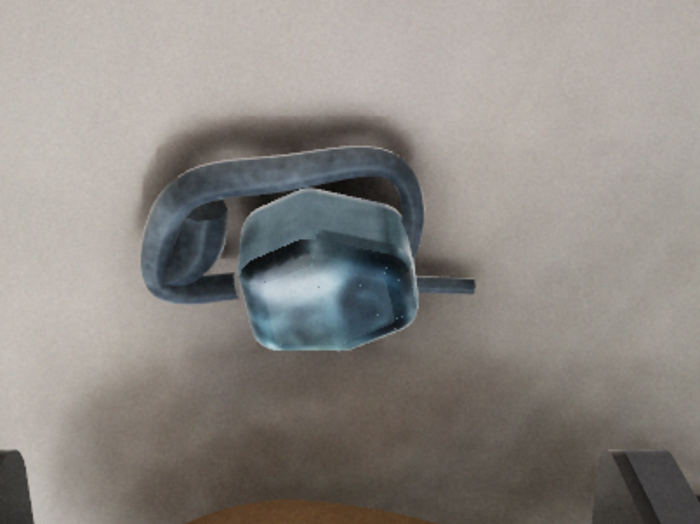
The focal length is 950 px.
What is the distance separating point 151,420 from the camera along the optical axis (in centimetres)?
23.9

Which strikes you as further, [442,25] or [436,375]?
[436,375]

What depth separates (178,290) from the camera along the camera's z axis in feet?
0.64

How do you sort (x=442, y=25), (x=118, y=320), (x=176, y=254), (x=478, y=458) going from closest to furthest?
(x=442, y=25), (x=176, y=254), (x=118, y=320), (x=478, y=458)

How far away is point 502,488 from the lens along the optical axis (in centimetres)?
25.8

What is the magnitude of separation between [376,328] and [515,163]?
4.3cm

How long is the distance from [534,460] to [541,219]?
8.1 cm

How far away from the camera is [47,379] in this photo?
229 mm

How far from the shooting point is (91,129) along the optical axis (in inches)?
7.22

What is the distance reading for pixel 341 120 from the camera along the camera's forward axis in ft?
0.60

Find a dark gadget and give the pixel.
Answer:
[334,245]

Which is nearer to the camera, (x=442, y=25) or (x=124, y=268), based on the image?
(x=442, y=25)

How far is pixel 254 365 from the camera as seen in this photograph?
226mm

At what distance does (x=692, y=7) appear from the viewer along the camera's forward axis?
0.17 metres

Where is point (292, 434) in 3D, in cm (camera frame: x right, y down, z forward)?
(-1.5, 4.4, 24.3)

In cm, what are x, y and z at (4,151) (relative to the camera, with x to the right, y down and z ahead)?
(-6.8, -2.2, 18.7)
